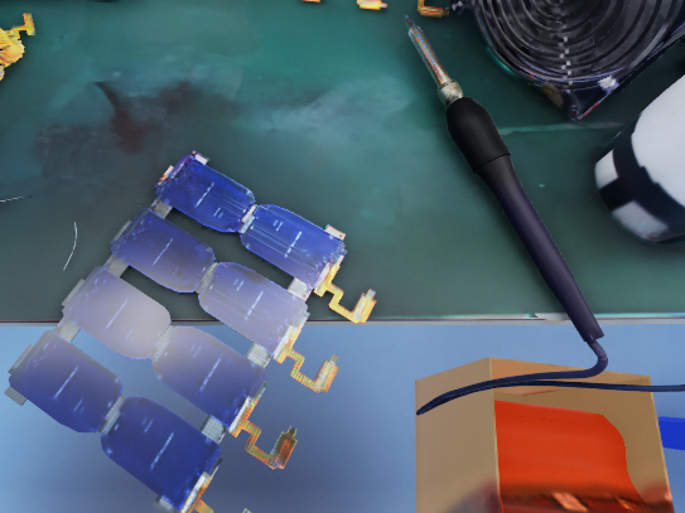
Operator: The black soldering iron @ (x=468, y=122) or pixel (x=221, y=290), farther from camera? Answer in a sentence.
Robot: Of the black soldering iron @ (x=468, y=122) and pixel (x=221, y=290), the one farther from the camera is the black soldering iron @ (x=468, y=122).
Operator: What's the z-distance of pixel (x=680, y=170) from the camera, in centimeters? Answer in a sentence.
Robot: The estimated depth of pixel (x=680, y=170) from the camera is 27.1 centimeters.
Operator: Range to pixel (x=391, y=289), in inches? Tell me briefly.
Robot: Pixel (x=391, y=289) lies at roughly 10.7 inches from the camera.
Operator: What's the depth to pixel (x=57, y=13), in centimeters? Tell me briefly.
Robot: Pixel (x=57, y=13) lies at roughly 29.7 centimeters from the camera.
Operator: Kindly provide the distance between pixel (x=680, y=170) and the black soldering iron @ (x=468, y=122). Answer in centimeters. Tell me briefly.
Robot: Pixel (x=680, y=170) and the black soldering iron @ (x=468, y=122) are 9.9 centimeters apart.
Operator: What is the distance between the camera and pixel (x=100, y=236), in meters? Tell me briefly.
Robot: The depth of pixel (x=100, y=236) is 0.248 meters.
